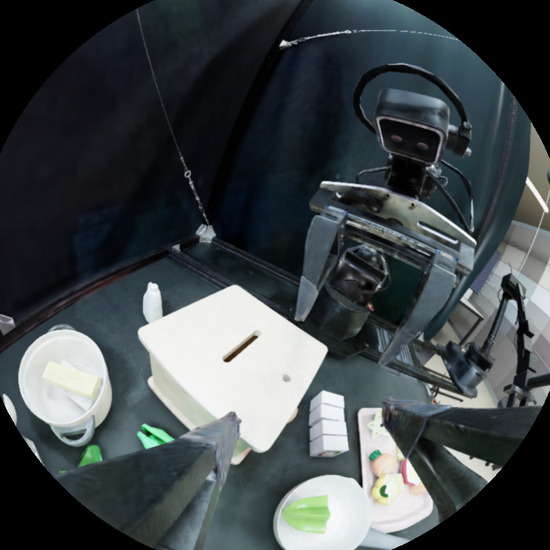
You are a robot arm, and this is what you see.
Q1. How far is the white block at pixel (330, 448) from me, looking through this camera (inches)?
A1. 7.0

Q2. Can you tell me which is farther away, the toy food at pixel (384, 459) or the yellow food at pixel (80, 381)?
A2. toy food

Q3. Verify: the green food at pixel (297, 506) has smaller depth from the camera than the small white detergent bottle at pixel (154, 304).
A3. yes

